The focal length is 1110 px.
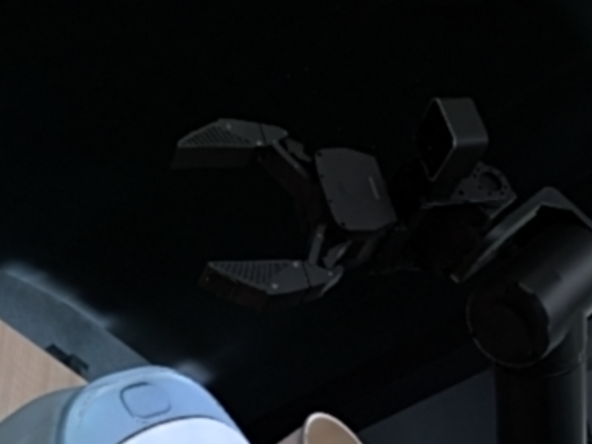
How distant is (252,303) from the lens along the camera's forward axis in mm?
826

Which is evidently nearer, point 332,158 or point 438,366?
point 332,158

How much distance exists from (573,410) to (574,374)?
0.03m

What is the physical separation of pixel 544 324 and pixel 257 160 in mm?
258

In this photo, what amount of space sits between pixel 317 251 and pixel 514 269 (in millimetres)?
161

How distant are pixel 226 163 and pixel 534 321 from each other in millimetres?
269

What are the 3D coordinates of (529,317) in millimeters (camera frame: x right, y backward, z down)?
(178, -875, 74)

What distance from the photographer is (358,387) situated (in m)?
2.06

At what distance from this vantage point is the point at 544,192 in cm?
94.7

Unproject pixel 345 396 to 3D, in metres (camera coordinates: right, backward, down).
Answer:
(0.092, -2.067, 0.322)

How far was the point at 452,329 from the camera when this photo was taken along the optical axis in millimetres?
2001

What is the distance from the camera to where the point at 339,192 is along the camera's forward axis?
0.87 metres

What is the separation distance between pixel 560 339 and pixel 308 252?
0.21 metres

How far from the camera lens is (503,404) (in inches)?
37.40

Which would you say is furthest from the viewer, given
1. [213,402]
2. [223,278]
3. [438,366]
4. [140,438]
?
[438,366]

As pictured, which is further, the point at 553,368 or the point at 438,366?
the point at 438,366

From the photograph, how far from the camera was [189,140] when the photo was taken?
87.6 centimetres

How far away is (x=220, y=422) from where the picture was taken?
2.143 ft

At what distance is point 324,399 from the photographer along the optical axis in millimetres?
2097

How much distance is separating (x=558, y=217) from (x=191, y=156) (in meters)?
0.31

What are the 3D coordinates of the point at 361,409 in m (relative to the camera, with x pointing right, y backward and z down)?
(0.122, -2.058, 0.345)

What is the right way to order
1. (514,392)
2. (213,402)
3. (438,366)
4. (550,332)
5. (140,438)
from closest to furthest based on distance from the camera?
(140,438), (213,402), (550,332), (514,392), (438,366)
